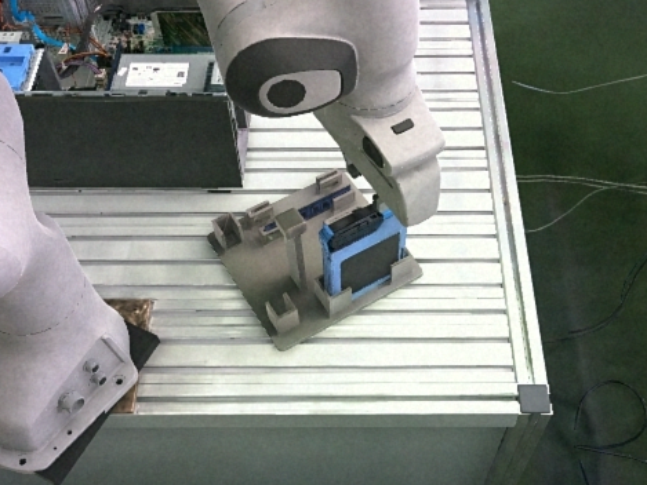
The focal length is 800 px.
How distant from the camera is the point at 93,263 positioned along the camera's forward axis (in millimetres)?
1096

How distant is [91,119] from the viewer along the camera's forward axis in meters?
1.04

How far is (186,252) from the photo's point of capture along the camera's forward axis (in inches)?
42.75

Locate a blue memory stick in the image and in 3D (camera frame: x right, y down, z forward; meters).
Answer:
(315, 207), at (-0.011, -0.048, 1.086)

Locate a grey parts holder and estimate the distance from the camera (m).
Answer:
(291, 281), 1.046 m

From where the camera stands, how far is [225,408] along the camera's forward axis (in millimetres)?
953

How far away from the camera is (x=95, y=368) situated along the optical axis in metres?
0.90

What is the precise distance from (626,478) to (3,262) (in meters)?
1.46

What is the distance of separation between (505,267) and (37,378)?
1.938ft

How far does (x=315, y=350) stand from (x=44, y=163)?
46.5cm

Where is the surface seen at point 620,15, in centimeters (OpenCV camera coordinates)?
(95.2, -72.9, 253.5)

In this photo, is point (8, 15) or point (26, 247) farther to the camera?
point (8, 15)

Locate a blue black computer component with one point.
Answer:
[373,236]

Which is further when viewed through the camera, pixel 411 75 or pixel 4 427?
pixel 4 427

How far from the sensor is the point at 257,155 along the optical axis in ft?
3.88

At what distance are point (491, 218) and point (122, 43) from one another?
64.8 cm

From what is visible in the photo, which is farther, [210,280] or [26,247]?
[210,280]

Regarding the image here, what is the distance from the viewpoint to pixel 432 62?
4.212 feet

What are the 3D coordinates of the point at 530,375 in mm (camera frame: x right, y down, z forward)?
(256, 164, 976)

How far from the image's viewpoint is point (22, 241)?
2.189 feet
